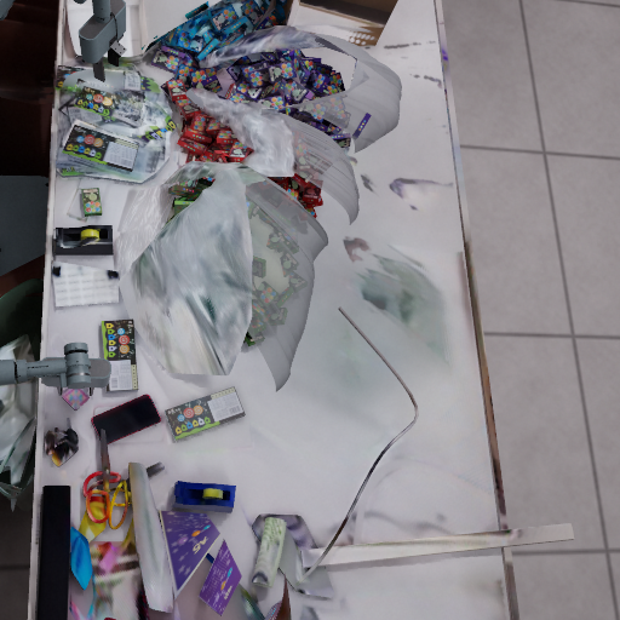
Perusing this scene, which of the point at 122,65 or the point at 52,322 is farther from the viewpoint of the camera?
the point at 122,65

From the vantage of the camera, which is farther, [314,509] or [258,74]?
[258,74]

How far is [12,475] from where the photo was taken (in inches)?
90.76

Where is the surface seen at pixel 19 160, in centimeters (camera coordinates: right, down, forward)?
(-98.0, -50.5, 315.9)

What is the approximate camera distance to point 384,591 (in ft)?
7.671

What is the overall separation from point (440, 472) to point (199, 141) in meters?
1.130

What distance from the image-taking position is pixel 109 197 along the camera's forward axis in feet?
8.363

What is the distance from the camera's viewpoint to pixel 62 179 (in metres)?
2.537

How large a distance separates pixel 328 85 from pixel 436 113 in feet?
1.249

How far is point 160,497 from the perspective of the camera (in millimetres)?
2296

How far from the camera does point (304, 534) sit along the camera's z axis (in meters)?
2.332

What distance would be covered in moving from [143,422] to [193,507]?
24.8 cm

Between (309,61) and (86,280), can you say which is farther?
(309,61)

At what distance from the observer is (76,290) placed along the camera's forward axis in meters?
2.427

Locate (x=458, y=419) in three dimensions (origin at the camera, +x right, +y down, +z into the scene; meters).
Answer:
(0.405, 0.299, 2.550)

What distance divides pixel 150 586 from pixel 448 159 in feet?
4.975

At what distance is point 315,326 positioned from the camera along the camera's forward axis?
2.552m

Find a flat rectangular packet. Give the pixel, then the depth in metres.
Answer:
(182, 417), 2.361 metres
